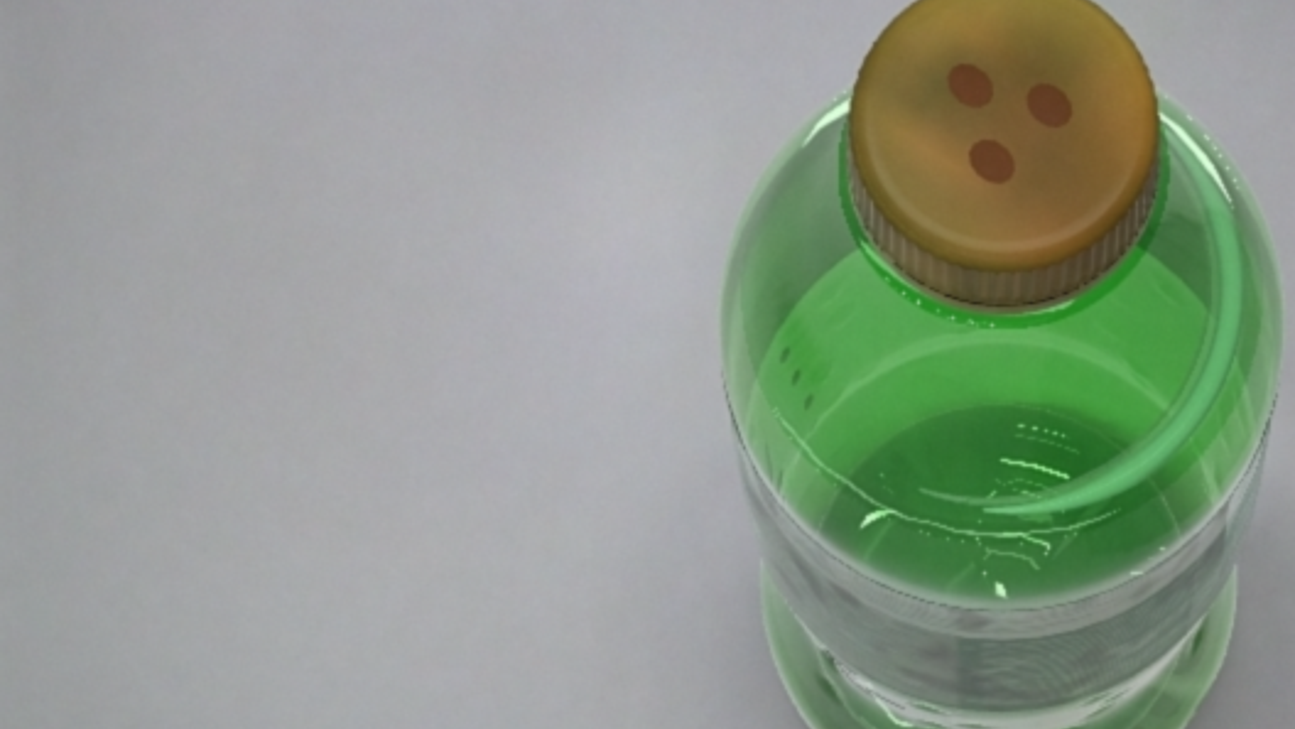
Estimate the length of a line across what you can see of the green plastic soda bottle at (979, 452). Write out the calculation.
Actual span ≈ 5.7 cm
Endpoints: (733, 448), (1265, 457)
Span in the image = √((1265 − 733)² + (457 − 448)²) = 532 px
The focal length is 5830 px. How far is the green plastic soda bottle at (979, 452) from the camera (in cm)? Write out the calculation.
Depth = focal length × actual span / span in the image = 5830 × 5.7 / 532 = 62.5 cm
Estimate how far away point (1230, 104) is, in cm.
81.2
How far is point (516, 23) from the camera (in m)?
0.815
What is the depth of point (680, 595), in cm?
79.5
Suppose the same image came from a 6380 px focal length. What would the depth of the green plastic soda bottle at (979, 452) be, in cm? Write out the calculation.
Depth = focal length × actual span / span in the image = 6380 × 5.7 / 532 = 68.4 cm
